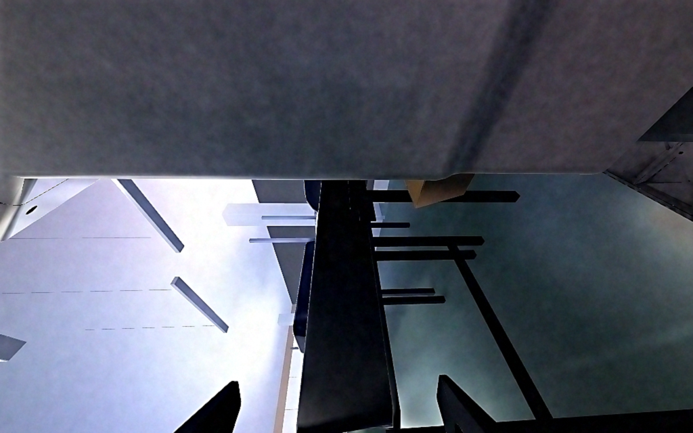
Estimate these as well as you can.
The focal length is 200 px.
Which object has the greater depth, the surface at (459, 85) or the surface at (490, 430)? the surface at (459, 85)
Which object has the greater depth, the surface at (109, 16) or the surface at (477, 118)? the surface at (477, 118)
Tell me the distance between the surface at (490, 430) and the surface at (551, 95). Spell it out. sixteen centimetres
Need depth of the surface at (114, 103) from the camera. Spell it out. ten centimetres
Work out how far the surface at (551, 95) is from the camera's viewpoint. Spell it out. eleven centimetres
